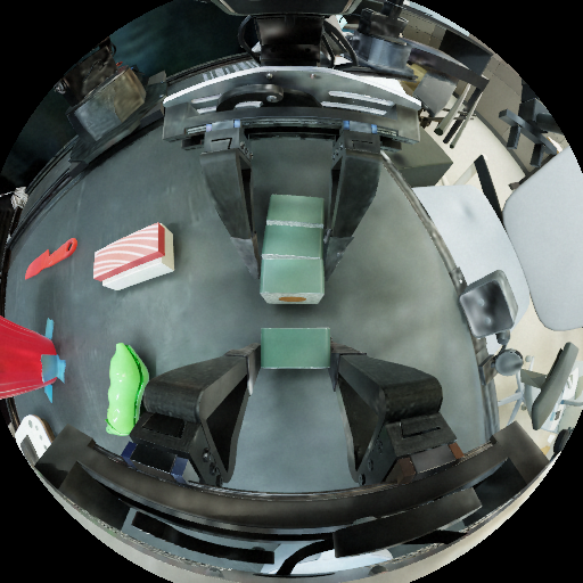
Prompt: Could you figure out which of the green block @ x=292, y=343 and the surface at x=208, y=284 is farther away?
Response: surface at x=208, y=284

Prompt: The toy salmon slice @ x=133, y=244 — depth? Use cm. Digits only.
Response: 14

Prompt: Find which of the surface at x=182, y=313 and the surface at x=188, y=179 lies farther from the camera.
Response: surface at x=188, y=179

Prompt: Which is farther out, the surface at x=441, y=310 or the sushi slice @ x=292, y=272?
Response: surface at x=441, y=310

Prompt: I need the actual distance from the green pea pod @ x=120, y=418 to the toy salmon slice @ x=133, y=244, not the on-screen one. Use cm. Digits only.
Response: 14

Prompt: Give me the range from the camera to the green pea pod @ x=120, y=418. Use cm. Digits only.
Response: 11

